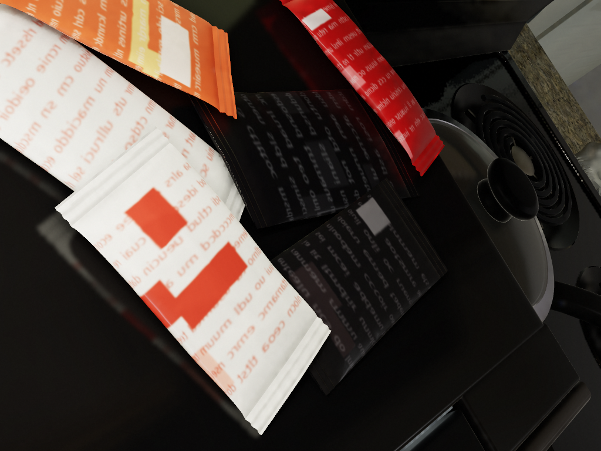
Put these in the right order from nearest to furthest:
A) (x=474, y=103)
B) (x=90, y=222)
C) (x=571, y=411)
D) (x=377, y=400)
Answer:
(x=90, y=222)
(x=377, y=400)
(x=571, y=411)
(x=474, y=103)

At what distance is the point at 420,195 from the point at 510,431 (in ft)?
0.379

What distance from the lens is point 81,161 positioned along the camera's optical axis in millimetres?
265

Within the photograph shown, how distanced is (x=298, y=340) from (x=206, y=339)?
40 mm

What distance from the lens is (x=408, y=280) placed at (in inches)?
13.93

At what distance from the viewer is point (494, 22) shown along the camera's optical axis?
1.098m

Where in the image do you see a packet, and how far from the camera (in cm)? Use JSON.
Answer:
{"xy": [259, 346], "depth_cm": 27.5}

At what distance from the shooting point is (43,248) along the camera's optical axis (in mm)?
249

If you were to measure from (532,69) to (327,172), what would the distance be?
3.735ft

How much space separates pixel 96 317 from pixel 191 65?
111mm

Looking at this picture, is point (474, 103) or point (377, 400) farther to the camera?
point (474, 103)

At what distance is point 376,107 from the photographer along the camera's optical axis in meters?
0.393

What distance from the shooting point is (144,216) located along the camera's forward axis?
10.39 inches

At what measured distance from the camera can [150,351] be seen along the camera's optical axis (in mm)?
256

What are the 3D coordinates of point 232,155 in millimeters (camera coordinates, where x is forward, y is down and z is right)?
(314, -26, -25)

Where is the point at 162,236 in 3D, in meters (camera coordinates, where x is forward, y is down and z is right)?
(0.265, 0.004, -0.043)

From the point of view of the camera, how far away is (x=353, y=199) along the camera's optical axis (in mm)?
356

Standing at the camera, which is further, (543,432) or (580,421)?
(580,421)
